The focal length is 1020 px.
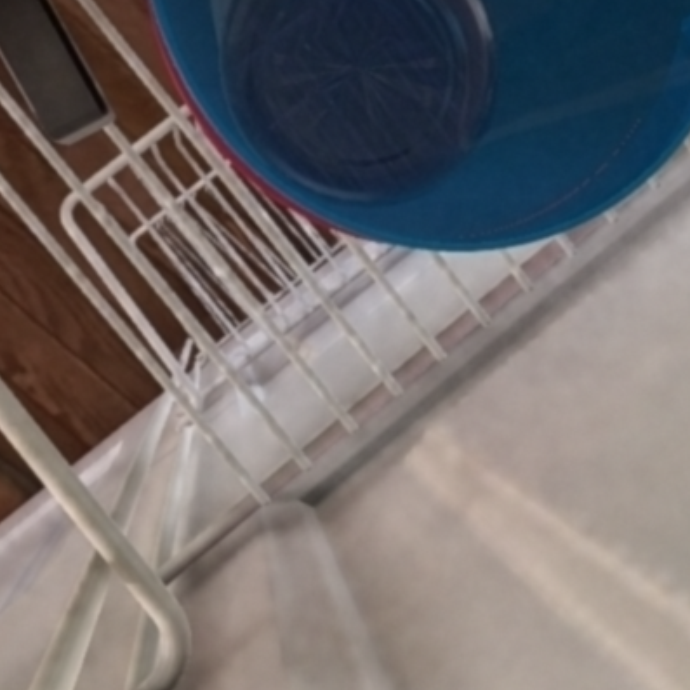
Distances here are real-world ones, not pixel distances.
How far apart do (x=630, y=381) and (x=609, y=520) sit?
1.66 inches

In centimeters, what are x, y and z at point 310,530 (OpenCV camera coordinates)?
(-0.8, 4.2, 22.9)

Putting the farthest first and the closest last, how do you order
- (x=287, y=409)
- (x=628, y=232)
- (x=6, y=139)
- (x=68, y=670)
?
(x=6, y=139) > (x=287, y=409) > (x=628, y=232) > (x=68, y=670)

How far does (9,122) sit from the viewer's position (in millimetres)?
955

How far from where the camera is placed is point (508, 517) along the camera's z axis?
15.9 centimetres

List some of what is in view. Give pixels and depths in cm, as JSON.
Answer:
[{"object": "blue cup", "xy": [362, 6], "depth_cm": 20.7}]

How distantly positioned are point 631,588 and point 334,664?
54mm

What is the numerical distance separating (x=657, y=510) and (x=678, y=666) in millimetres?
26

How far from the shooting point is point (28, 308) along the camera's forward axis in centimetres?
96.9

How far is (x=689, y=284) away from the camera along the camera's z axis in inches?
7.33

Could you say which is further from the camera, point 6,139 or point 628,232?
point 6,139

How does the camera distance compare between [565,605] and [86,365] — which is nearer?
[565,605]

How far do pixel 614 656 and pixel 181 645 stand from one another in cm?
8.3

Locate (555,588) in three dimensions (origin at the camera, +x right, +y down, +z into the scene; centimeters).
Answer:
(2.7, 3.2, 13.2)

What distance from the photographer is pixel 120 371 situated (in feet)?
3.229

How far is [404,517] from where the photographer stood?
0.667ft

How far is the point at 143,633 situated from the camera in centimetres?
20.0

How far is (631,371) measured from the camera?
0.168m
